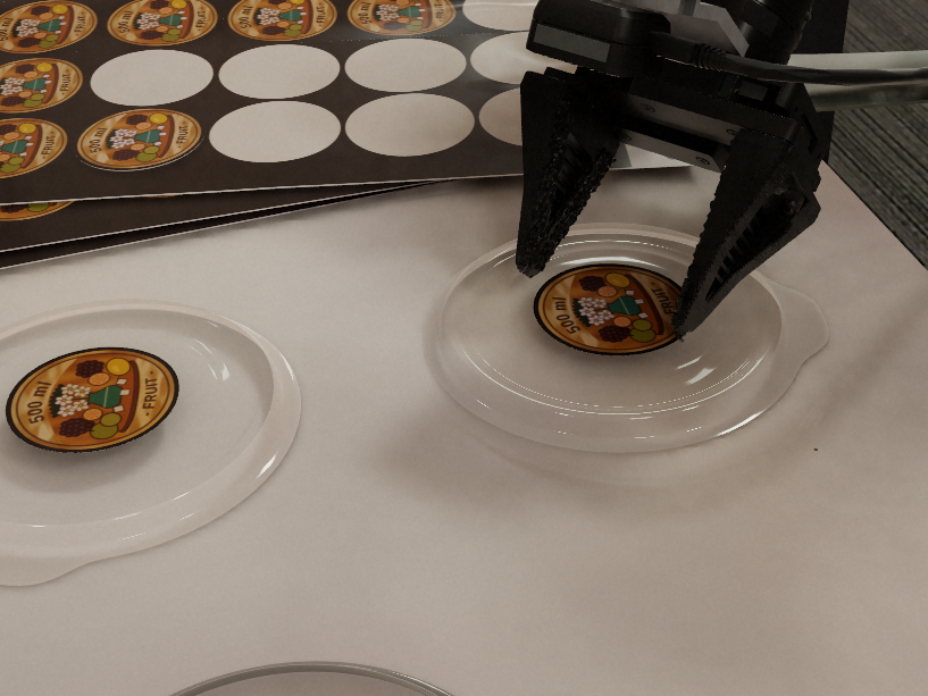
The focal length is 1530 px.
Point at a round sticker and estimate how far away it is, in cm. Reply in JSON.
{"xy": [109, 385], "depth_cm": 58.0}
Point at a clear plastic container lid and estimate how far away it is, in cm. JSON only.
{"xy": [626, 407], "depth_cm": 57.2}
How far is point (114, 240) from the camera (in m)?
0.68
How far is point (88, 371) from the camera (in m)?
0.59
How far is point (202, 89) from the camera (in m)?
0.78
